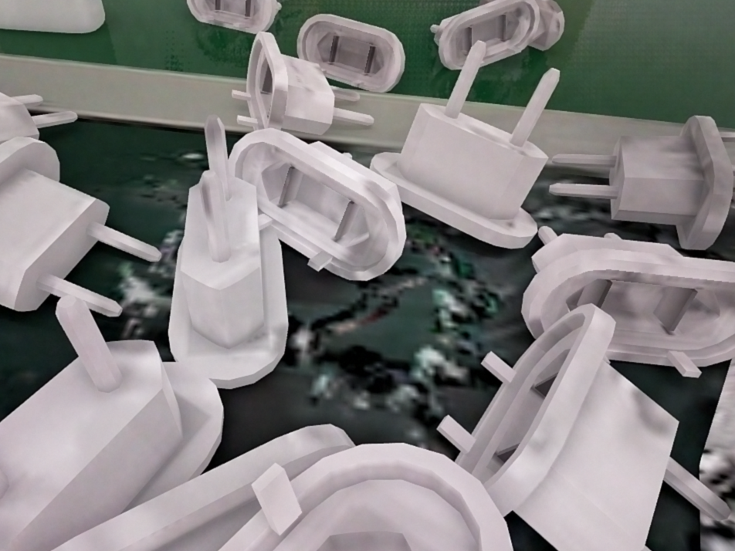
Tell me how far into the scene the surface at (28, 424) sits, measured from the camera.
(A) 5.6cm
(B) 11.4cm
A

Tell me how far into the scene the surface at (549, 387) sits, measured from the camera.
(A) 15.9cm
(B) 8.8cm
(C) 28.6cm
B

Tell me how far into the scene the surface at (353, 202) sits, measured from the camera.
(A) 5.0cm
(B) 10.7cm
B

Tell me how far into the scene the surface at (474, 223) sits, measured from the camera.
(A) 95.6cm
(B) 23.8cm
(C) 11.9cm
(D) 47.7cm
C

